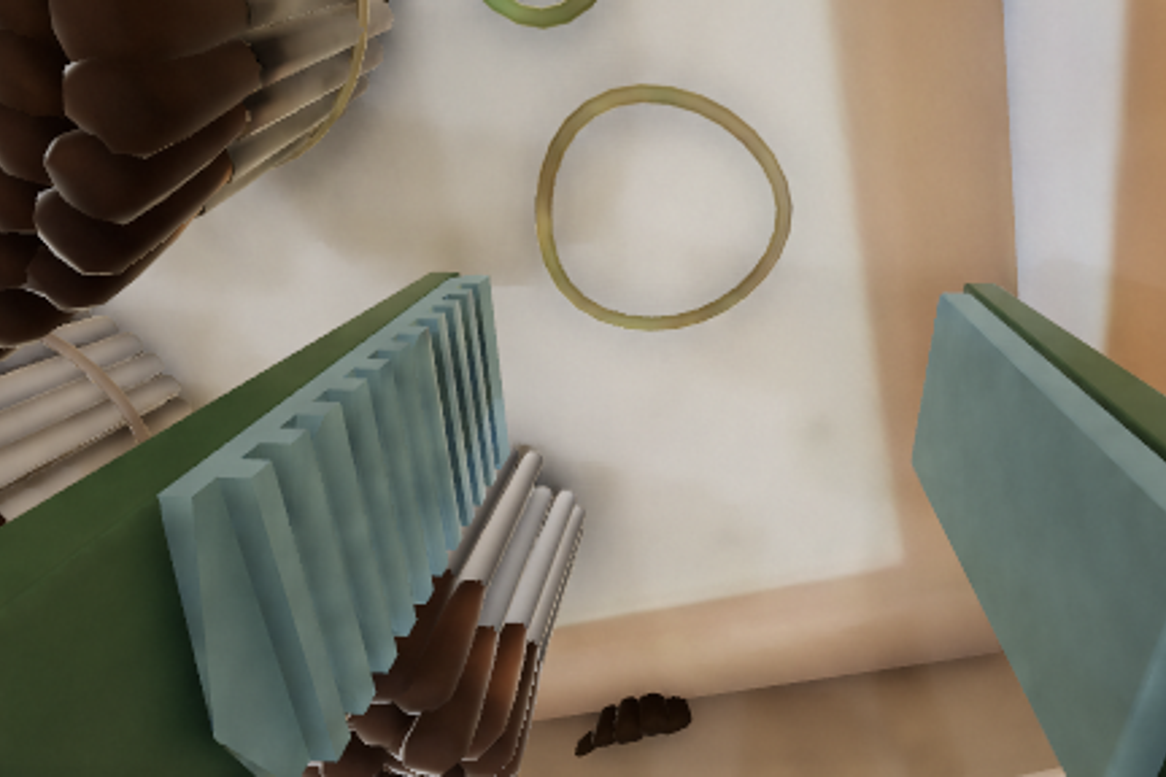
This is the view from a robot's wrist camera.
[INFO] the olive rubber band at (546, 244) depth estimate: 5 inches.
